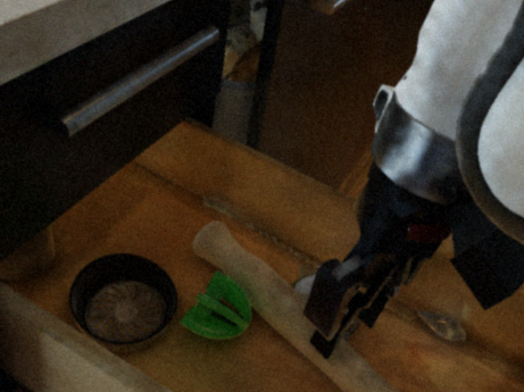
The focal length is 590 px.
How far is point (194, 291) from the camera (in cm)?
57.3
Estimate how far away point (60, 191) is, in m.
0.45
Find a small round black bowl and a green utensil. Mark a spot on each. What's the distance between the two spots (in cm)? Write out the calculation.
Small round black bowl: at (92, 275), depth ≈ 53.9 cm
Green utensil: at (210, 300), depth ≈ 50.3 cm
Gap across the image ≈ 11.4 cm
Depth gap = 53.9 - 50.3 = 3.6 cm
Distance = √(gap across the image² + depth gap²) = √(11.4² + 3.6²) = 12.0 cm
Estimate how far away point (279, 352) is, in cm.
53.8
